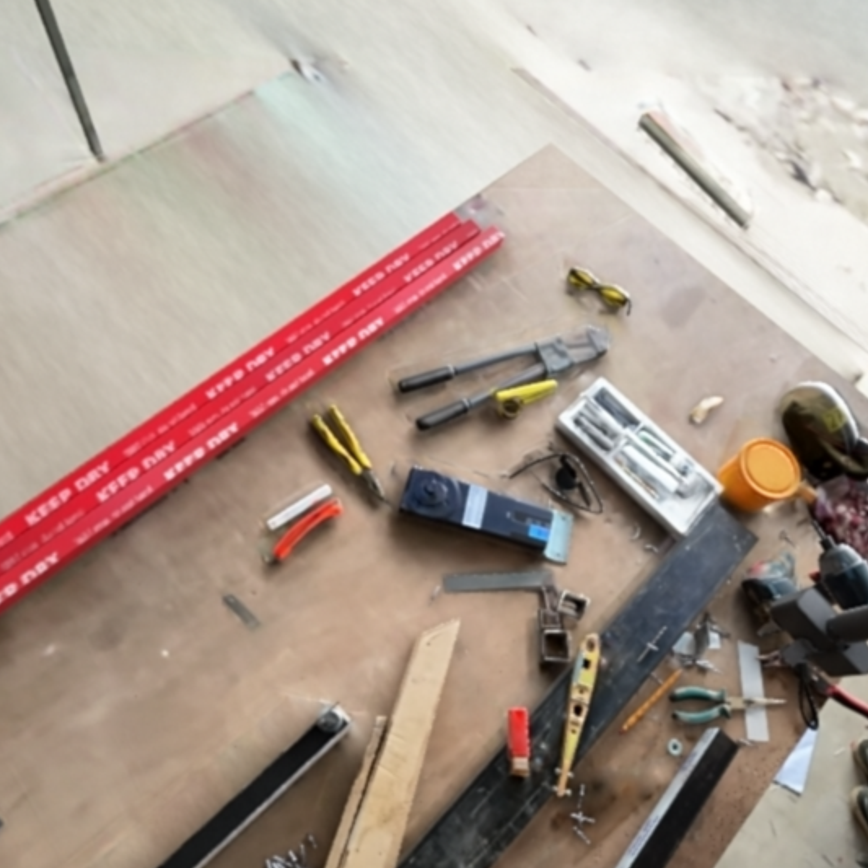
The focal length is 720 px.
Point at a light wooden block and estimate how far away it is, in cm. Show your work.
Location: (373, 842)
Edge pixels: (368, 741), (423, 760)
Size in pixels = √((423 - 368)² + (760 - 741)²) = 58 px
Physical size ≈ 9.2 cm
Depth = focal length × physical size / size in pixels = 720 × 9.2 / 58 = 114.2 cm
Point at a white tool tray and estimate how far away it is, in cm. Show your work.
Location: (668, 518)
Edge pixels: (577, 400), (702, 516)
Size in pixels = √((702 - 577)² + (516 - 400)²) = 171 px
Physical size ≈ 33.3 cm
Depth = focal length × physical size / size in pixels = 720 × 33.3 / 171 = 140.2 cm
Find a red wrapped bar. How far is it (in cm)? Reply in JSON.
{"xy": [407, 302], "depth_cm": 149.7}
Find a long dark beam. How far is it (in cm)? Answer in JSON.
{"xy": [489, 832], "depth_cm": 112.3}
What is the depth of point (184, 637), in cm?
121.2
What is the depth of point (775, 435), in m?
1.551
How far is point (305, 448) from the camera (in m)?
1.379
